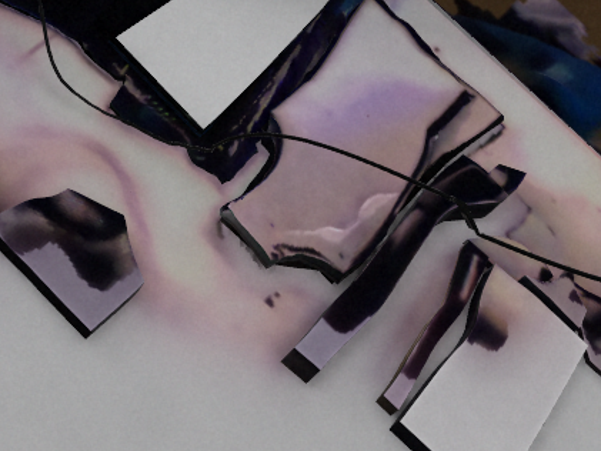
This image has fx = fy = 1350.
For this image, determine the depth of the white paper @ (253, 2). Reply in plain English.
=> 2.73 m or so.
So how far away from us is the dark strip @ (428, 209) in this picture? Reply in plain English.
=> About 2.63 m.
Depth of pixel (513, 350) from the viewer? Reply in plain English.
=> I'd say 2.59 m.
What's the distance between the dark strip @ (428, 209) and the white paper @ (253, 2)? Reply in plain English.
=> Best guess: 0.55 m.
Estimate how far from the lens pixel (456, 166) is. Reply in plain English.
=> About 2.70 m from the camera.
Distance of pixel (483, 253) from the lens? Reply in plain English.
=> I'd estimate 2.68 m.
